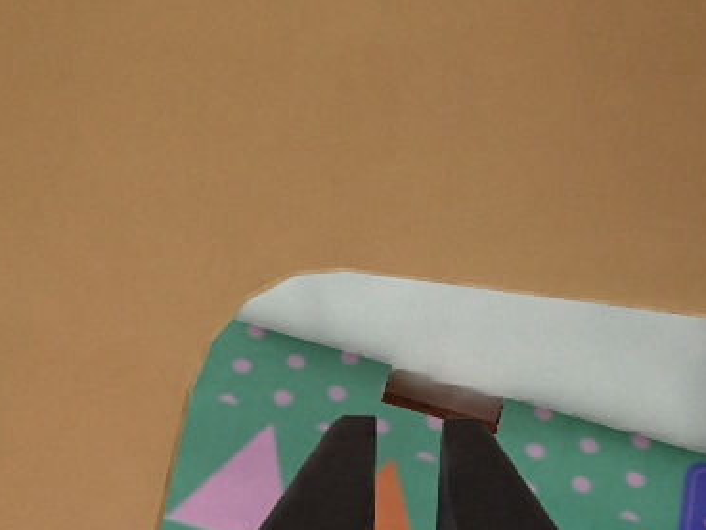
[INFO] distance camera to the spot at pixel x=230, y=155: 243 mm
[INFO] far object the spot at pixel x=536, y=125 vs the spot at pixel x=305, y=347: The spot at pixel x=305, y=347
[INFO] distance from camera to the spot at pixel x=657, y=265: 225 mm
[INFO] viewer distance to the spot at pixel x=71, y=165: 248 mm
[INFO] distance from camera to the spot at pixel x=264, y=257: 237 mm
